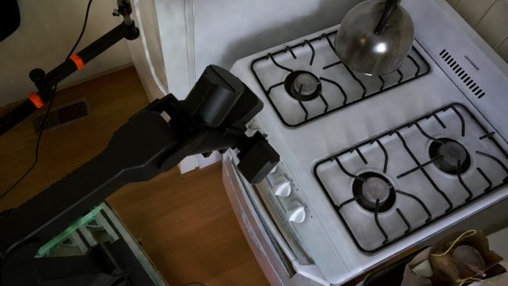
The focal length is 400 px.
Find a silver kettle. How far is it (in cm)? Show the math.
Pixel: (352, 39)
Endpoints: (363, 1), (403, 61)
Apparent size = √((403 - 363)² + (61 - 1)²) = 72 px
Actual size ≈ 18.2 cm
Depth = focal length × actual size / apparent size = 400 × 18.2 / 72 = 101.1 cm
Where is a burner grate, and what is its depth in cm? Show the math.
Pixel: (395, 131)
Endpoints: (393, 129), (438, 220)
Apparent size = √((438 - 393)² + (220 - 129)²) = 102 px
Actual size ≈ 22.7 cm
Depth = focal length × actual size / apparent size = 400 × 22.7 / 102 = 89.0 cm
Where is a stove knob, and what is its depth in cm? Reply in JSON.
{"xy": [279, 187], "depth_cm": 96.0}
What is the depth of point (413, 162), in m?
0.982
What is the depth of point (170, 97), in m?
0.520
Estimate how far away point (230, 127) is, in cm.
57.7
